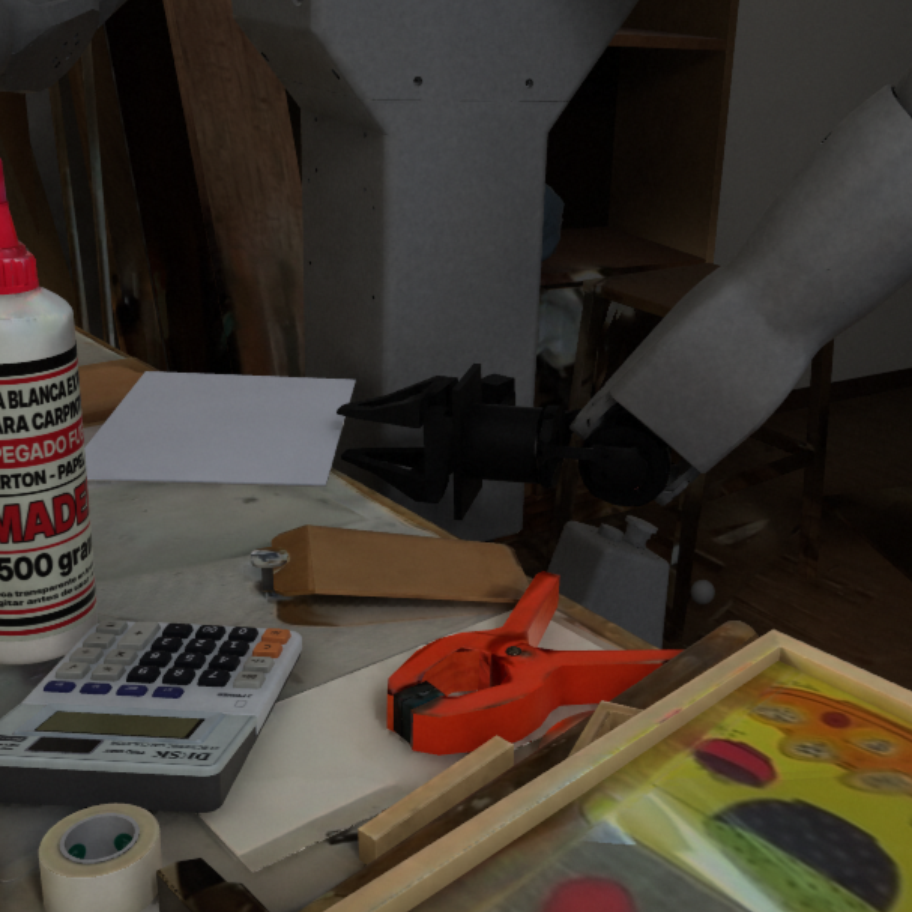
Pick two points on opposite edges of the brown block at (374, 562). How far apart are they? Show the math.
Actual size ≈ 15.8 cm
Edge pixels: (251, 559), (521, 567)
Apparent size = sqrt((521 - 251)^2 + (567 - 559)^2) = 270 px
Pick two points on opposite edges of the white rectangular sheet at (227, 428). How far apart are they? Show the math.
Actual size ≈ 17.4 cm
Edge pixels: (102, 425), (340, 432)
Apparent size = sqrt((340 - 102)^2 + (432 - 425)^2) = 238 px
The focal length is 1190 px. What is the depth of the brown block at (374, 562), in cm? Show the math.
Distance = focal length * actual size / apparent size = 1190 * 15.8 / 270 = 69.6 cm
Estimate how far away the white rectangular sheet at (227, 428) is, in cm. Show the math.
Distance = focal length * actual size / apparent size = 1190 * 17.4 / 238 = 87.0 cm
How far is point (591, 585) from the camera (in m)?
1.31
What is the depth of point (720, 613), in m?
2.54
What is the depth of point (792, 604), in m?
2.60
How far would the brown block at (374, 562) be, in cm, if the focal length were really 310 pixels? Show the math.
Distance = focal length * actual size / apparent size = 310 * 15.8 / 270 = 18.1 cm
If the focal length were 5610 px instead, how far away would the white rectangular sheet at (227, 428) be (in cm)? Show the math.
Distance = focal length * actual size / apparent size = 5610 * 17.4 / 238 = 410.1 cm
